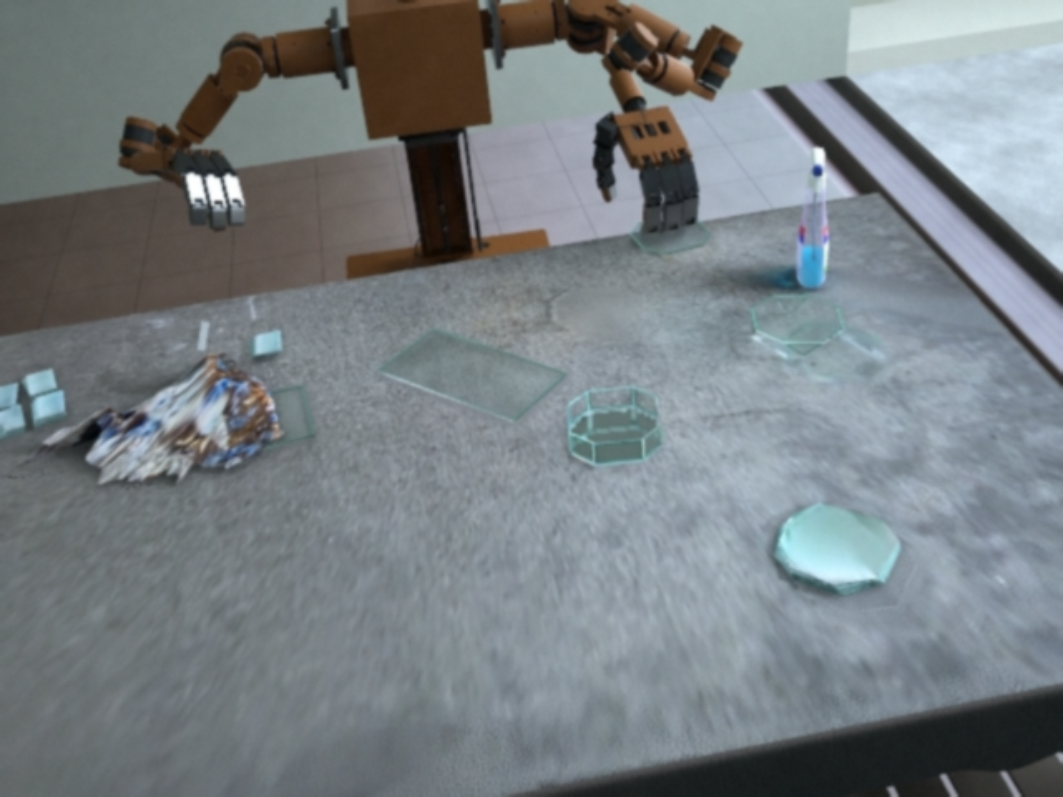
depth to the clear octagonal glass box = 1.9 meters
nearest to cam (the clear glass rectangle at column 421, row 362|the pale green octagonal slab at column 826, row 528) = The pale green octagonal slab
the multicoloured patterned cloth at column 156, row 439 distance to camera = 2.0 meters
